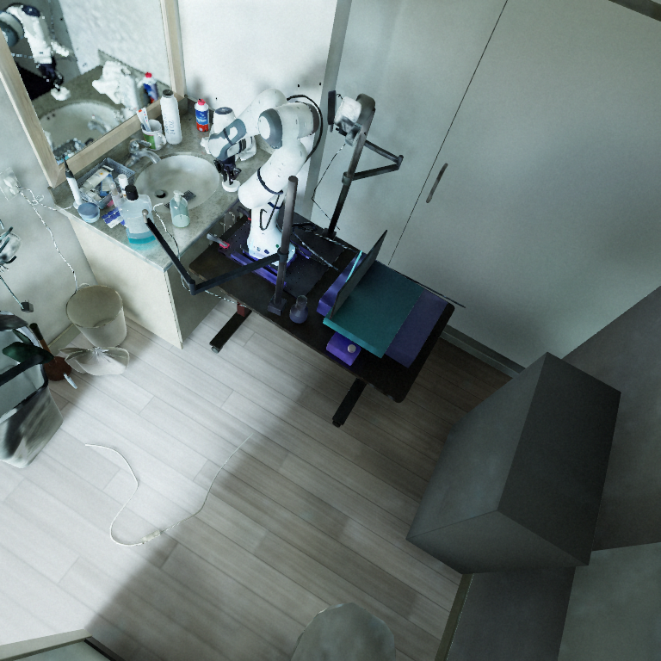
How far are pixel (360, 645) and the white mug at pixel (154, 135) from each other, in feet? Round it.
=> 8 feet
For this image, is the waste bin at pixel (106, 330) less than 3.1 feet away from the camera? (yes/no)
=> No
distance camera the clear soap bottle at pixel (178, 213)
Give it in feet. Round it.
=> 6 feet
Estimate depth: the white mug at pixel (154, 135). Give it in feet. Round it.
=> 7 feet
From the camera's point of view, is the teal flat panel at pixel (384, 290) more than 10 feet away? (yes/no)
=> No
